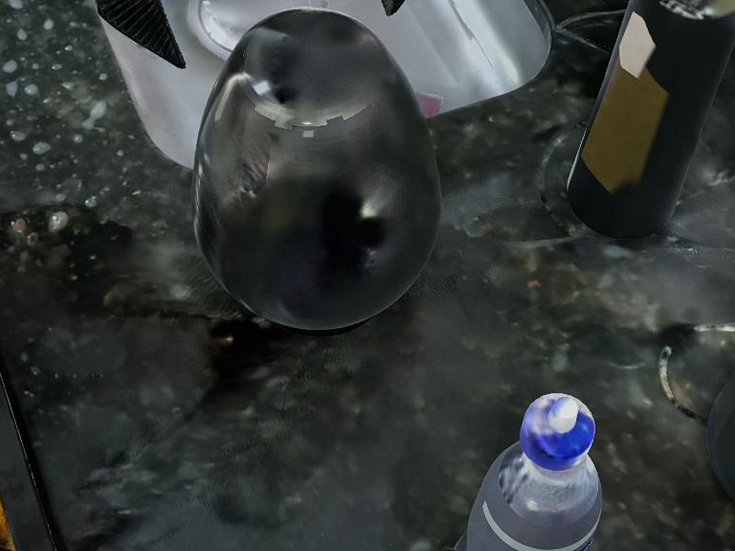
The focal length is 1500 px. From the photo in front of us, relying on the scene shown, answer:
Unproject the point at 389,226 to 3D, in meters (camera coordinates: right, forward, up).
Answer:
(0.012, 0.768, 0.025)

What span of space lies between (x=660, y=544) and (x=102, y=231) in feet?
1.232

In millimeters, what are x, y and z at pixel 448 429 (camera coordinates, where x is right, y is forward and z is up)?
(46, 851, -87)

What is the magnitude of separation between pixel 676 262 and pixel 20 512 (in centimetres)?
41.4

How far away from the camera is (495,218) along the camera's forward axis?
0.927m

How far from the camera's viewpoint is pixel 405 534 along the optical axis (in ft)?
2.682

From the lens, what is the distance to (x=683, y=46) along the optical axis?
76.9 centimetres

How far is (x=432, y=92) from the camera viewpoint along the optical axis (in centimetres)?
112.4

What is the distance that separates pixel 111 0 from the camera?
0.625 m

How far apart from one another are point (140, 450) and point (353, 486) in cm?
12.1

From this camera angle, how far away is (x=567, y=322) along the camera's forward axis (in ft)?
2.922

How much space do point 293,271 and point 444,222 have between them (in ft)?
0.573

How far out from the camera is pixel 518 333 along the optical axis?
0.885 metres

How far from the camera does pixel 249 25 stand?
115.1cm

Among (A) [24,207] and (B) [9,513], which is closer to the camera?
(B) [9,513]

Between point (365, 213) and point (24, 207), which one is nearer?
point (365, 213)

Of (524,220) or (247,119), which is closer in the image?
(247,119)
